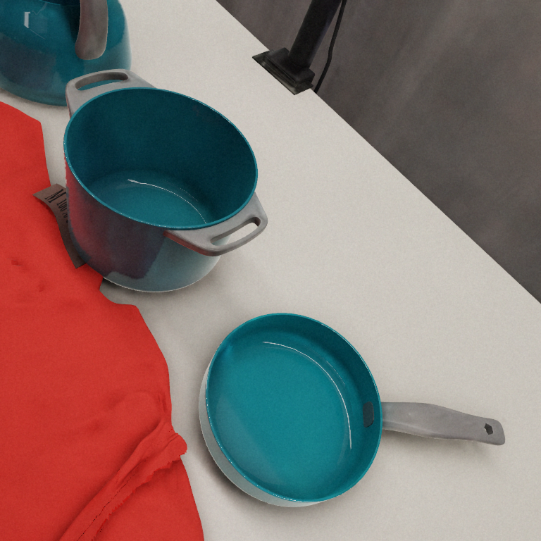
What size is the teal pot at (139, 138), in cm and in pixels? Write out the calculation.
Physical span ≈ 13.2 cm
Edges: (159, 88), (171, 290)
Span in pixels = sqrt((171 - 159)^2 + (290 - 88)^2) = 202 px
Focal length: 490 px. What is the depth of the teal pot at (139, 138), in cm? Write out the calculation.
Distance from the camera = focal length * physical span / span in pixels = 490 * 13.2 / 202 = 32.0 cm
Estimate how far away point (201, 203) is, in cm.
38.2
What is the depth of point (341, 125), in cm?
51.1
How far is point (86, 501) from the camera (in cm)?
25.0
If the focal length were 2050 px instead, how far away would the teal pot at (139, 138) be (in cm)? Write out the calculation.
Distance from the camera = focal length * physical span / span in pixels = 2050 * 13.2 / 202 = 134.0 cm
